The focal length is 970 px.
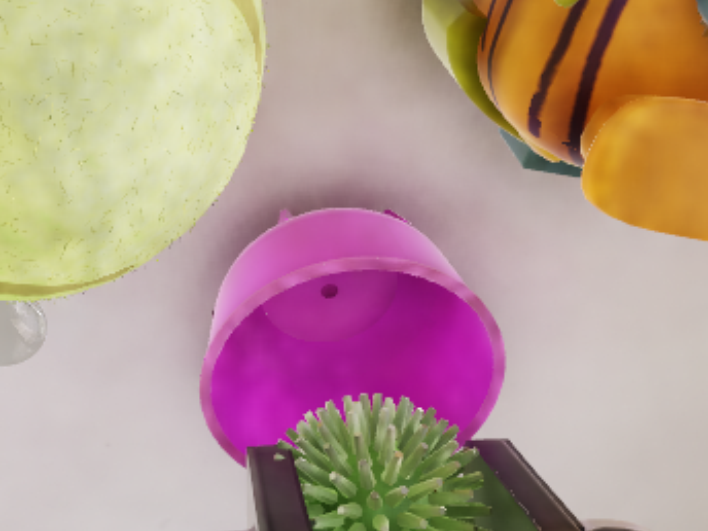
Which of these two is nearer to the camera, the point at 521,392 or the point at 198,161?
the point at 198,161

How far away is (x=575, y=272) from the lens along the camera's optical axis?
0.735 feet

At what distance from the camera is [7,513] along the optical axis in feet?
0.785

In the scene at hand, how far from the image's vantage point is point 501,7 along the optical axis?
0.493 feet

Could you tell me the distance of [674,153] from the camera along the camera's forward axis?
0.435ft

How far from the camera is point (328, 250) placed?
0.574 feet

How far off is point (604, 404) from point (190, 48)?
0.575 feet

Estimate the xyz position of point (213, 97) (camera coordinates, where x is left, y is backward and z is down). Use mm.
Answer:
(16, -108, -19)

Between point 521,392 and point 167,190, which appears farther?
point 521,392

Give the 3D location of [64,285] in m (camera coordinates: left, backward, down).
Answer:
(0.035, -0.114, 0.002)

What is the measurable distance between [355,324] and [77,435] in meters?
0.074

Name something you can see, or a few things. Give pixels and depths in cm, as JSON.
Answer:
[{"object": "green spiky ball", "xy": [365, 476], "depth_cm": 14.9}]

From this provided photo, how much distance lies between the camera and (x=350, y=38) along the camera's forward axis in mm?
184

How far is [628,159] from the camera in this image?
13.1 centimetres

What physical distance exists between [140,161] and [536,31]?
0.215 ft

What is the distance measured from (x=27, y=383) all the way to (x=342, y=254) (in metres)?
0.091

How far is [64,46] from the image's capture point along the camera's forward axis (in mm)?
94
